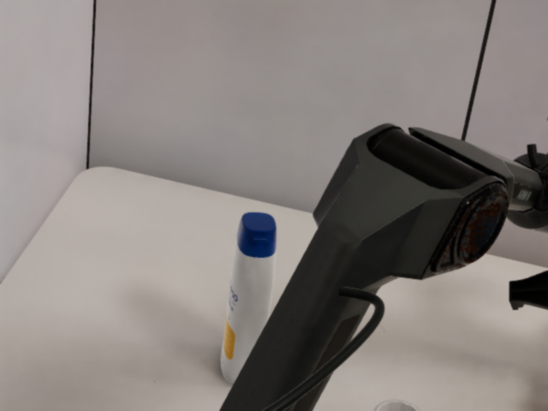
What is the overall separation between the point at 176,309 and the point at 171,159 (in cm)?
23.5

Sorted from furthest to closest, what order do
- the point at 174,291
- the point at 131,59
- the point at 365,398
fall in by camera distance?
1. the point at 131,59
2. the point at 174,291
3. the point at 365,398

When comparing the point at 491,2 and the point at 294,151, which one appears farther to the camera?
the point at 294,151

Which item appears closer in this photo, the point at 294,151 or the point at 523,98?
the point at 523,98

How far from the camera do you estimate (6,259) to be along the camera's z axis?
54.68 inches

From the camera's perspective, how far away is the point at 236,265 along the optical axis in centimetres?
123.0

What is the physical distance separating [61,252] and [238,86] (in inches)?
10.04

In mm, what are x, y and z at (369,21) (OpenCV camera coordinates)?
(96, -184, 1412)

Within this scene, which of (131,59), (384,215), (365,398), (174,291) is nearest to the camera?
(384,215)

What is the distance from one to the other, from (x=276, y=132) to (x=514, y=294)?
36.3cm

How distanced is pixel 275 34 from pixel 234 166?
0.560ft

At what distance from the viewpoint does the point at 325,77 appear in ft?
4.780

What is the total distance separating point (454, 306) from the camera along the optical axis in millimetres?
1429

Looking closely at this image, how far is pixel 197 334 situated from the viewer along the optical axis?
1.349 m

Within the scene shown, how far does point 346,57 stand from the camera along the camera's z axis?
1.440 m

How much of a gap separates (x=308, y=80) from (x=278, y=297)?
23.1 cm

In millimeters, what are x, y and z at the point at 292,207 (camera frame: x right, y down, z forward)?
(20, 2, 1553)

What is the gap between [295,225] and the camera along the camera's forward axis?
4.976ft

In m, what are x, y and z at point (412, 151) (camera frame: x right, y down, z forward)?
(0.088, -0.035, 0.897)

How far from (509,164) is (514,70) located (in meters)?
0.473

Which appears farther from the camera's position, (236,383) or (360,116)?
(360,116)

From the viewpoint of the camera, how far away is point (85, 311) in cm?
136.0

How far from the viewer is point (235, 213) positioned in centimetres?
152.3
